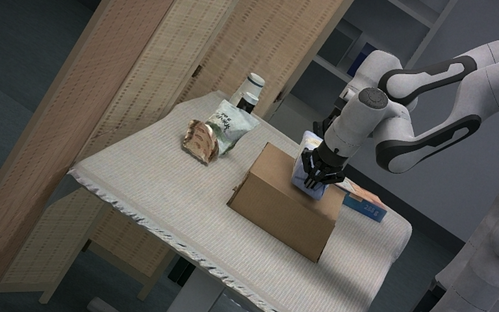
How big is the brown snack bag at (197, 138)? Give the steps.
Actual size ≈ 10.0 cm
Edges: (187, 131), (218, 151)
Size in the image = sqrt((218 - 187)^2 + (151 - 131)^2) = 37 px
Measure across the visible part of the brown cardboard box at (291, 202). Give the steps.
Actual size ≈ 25.6 cm
Edges: (246, 172), (333, 230)
Size in the image = sqrt((333 - 246)^2 + (230 - 172)^2) = 105 px
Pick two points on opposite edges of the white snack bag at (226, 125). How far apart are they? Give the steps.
Actual size ≈ 9.9 cm
Edges: (214, 112), (239, 139)
Size in the image = sqrt((239 - 214)^2 + (139 - 112)^2) = 37 px
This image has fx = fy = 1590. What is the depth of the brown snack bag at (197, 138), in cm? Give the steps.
Distance from the camera = focal length * actual size / size in the image = 1590 * 10.0 / 37 = 429.7 cm
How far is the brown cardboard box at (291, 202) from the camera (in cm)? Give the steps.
Distance from the camera = focal length * actual size / size in the image = 1590 * 25.6 / 105 = 387.7 cm
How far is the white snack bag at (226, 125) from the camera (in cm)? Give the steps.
Distance from the camera = focal length * actual size / size in the image = 1590 * 9.9 / 37 = 425.4 cm
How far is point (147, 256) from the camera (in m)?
5.085
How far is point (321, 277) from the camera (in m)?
3.856
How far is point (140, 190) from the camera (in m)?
3.660
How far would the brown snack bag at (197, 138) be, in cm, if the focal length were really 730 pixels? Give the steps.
Distance from the camera = focal length * actual size / size in the image = 730 * 10.0 / 37 = 197.3 cm
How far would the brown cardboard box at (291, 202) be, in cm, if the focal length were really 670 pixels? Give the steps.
Distance from the camera = focal length * actual size / size in the image = 670 * 25.6 / 105 = 163.4 cm
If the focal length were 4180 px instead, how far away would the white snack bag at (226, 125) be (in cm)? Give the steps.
Distance from the camera = focal length * actual size / size in the image = 4180 * 9.9 / 37 = 1118.4 cm
